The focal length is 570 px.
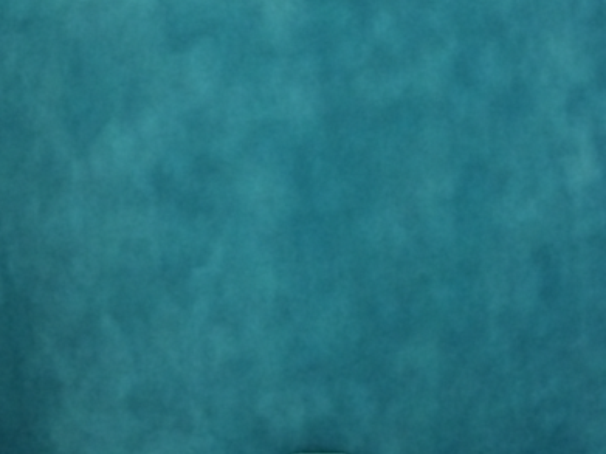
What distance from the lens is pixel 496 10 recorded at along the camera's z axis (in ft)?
0.782

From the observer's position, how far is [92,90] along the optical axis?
24.0 cm

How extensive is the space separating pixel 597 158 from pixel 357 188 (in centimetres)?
11.3

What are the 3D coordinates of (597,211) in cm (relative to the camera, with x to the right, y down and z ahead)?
(13.3, -0.6, 23.4)

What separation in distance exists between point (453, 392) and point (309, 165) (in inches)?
4.55

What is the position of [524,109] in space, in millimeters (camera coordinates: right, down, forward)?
(99, -52, 236)

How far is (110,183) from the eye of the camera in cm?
23.8

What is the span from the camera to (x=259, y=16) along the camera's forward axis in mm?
240

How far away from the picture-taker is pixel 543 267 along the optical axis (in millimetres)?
233

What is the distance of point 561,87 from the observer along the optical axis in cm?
23.6

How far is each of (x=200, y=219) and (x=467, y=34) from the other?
5.63 inches

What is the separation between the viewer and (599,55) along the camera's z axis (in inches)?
9.32

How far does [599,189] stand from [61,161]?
9.58 inches

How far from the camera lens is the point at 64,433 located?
23.4 centimetres

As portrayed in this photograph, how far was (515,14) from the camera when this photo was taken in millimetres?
238

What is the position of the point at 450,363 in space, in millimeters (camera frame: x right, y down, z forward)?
(62, 58, 233)
